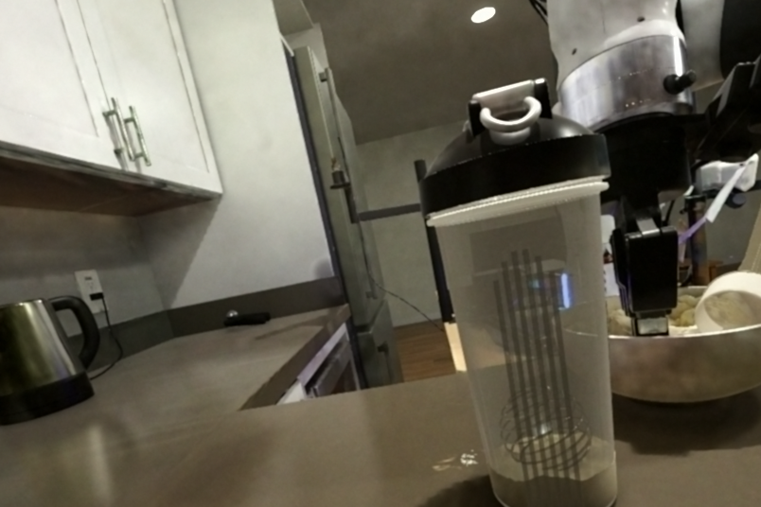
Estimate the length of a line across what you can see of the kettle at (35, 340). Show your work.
Actual size ≈ 14.6 cm
Edges: (25, 300), (46, 384)
Size in pixels = √((46 - 25)² + (384 - 300)²) = 87 px
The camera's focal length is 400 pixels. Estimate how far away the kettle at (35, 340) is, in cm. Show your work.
Depth = focal length · actual size / size in pixels = 400 · 14.6 / 87 = 67.1 cm
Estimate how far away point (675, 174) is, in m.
0.277
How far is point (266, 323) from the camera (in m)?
1.311
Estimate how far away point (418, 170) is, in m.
1.173
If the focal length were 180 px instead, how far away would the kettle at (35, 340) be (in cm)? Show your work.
Depth = focal length · actual size / size in pixels = 180 · 14.6 / 87 = 30.2 cm
